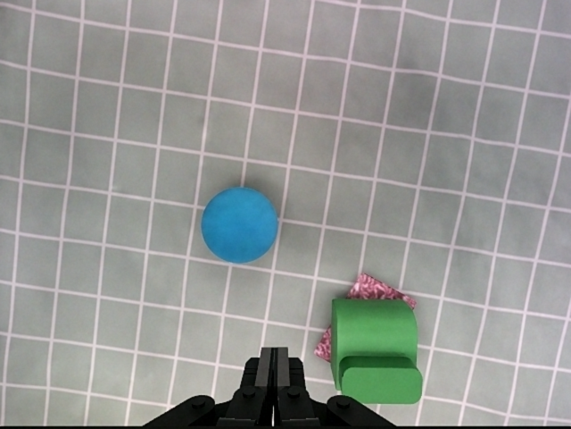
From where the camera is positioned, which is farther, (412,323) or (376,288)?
(376,288)

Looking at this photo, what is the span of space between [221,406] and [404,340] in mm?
184

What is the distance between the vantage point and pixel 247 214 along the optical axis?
25.1cm

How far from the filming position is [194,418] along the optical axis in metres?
0.120

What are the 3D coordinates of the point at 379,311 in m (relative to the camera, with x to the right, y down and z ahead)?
(0.077, 0.079, 0.283)

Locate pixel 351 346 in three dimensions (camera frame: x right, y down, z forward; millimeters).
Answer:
(53, 104, 275)

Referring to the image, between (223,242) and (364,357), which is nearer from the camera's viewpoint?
(223,242)

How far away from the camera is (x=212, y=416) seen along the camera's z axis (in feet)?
0.413

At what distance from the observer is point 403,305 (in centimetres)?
29.2

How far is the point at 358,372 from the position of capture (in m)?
0.258

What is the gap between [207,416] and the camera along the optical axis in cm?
12.3

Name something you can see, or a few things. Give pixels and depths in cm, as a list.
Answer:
- pink patterned rectangle [365, 288]: 30.7 cm
- green toy block [382, 331]: 27.4 cm
- blue ball [230, 221]: 24.8 cm

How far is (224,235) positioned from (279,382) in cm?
12.6

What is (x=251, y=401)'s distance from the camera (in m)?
0.129

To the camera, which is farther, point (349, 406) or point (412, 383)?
point (412, 383)

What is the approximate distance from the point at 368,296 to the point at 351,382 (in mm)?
76

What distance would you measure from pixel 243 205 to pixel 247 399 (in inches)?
5.70

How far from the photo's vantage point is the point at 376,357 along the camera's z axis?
0.272m
